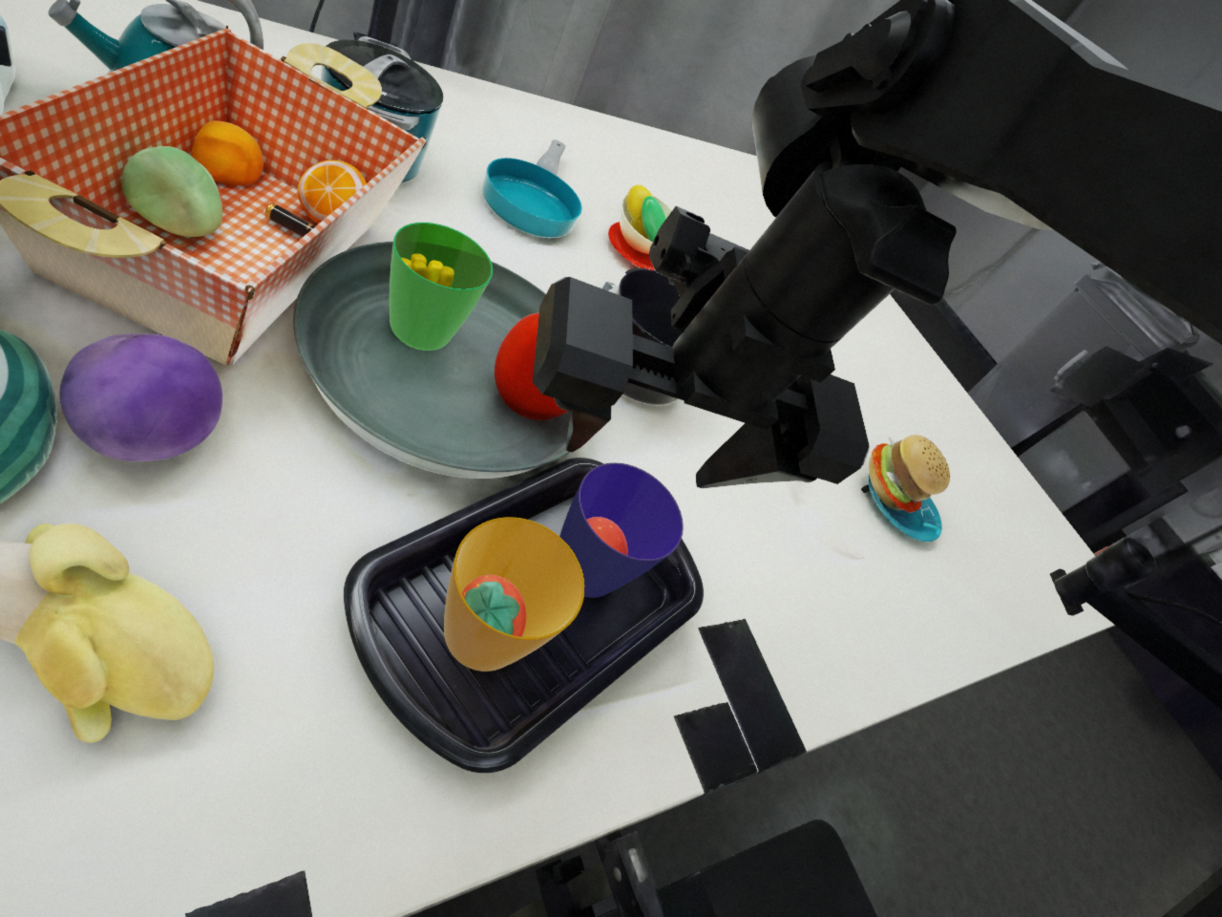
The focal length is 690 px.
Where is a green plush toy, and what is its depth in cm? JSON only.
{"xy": [179, 198], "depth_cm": 50.6}
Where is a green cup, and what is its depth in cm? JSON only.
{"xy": [416, 308], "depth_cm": 53.1}
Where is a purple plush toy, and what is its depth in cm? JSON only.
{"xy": [128, 415], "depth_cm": 38.6}
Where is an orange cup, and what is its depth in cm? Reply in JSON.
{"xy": [546, 584], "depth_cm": 43.9}
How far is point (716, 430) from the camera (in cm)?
69.9
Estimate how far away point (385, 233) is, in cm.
65.9
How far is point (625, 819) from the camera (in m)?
0.423
